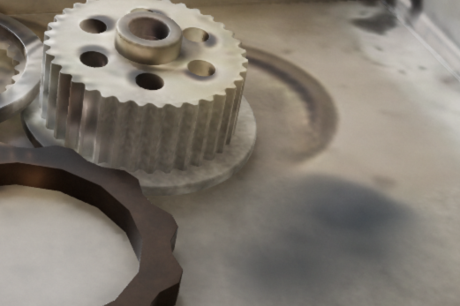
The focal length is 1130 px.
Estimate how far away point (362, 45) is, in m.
0.58
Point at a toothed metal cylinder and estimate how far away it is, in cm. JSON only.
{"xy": [134, 92], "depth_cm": 45.0}
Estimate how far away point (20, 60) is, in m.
0.52
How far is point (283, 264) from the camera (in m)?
0.43
